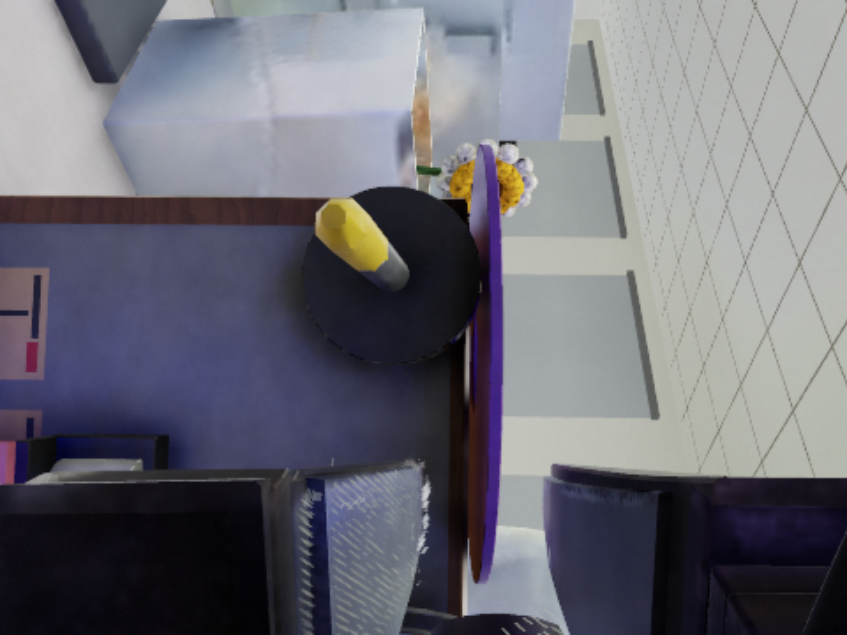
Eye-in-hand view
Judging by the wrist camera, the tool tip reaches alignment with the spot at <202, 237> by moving up.
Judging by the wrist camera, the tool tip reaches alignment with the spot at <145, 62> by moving up.
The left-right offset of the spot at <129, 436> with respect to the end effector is 9.0 centimeters left.
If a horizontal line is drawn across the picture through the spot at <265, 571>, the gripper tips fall above it.
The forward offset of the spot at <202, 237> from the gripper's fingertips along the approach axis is 6.0 centimeters.
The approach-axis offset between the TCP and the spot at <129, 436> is 4.1 centimeters.
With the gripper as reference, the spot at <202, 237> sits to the left.
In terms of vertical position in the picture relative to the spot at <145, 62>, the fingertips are further down.
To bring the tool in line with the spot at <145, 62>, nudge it left.
